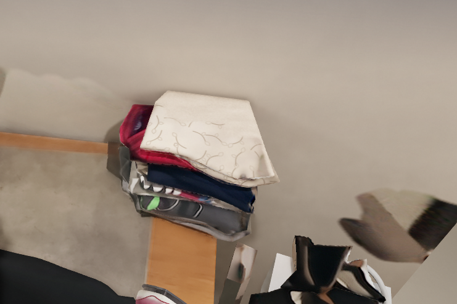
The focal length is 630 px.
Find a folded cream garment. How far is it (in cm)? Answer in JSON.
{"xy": [241, 160], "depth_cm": 99.3}
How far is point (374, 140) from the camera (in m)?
1.119
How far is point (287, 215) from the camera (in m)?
1.356
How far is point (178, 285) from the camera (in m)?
1.055
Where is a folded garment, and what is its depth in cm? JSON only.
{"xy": [201, 214], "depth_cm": 107.5}
